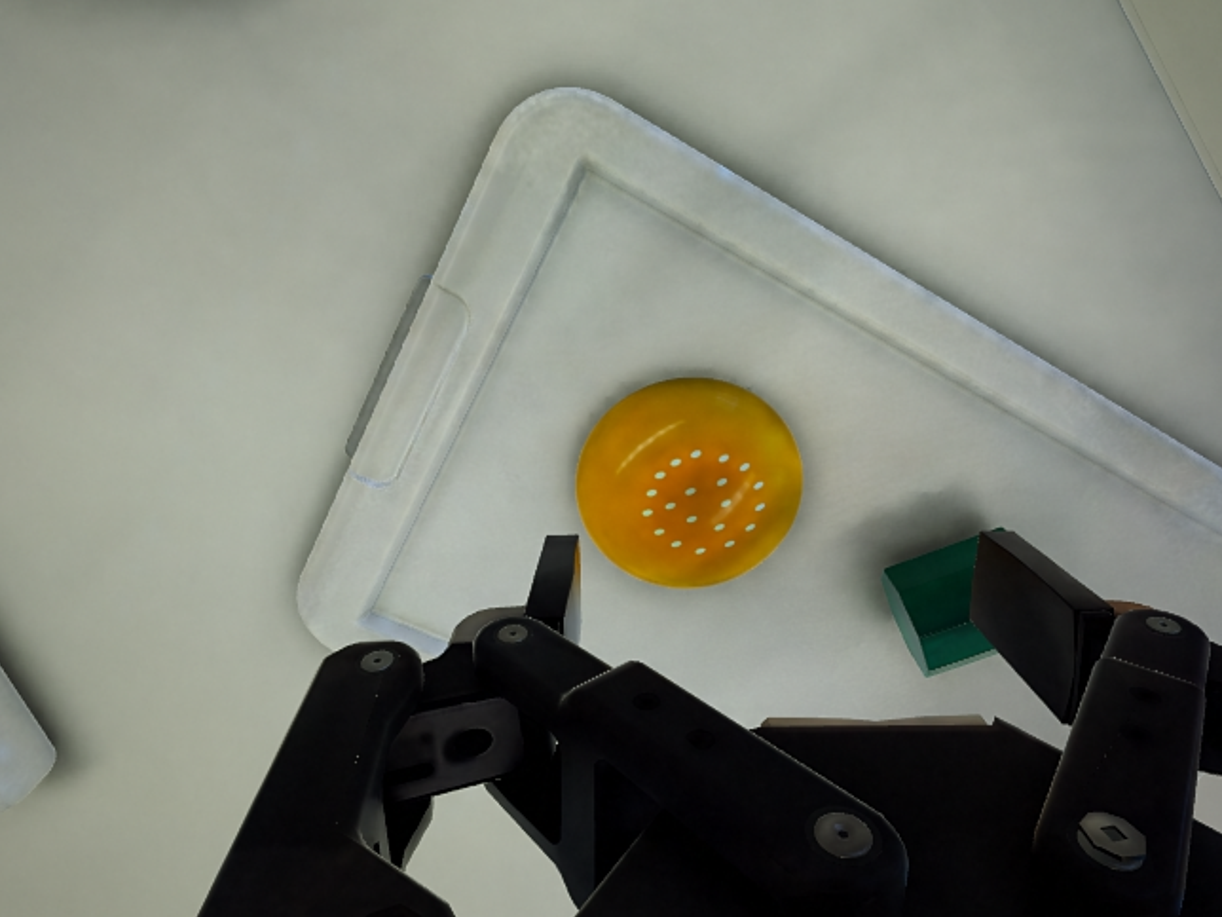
Side to side, the width of the orange toy is about 7.0cm.
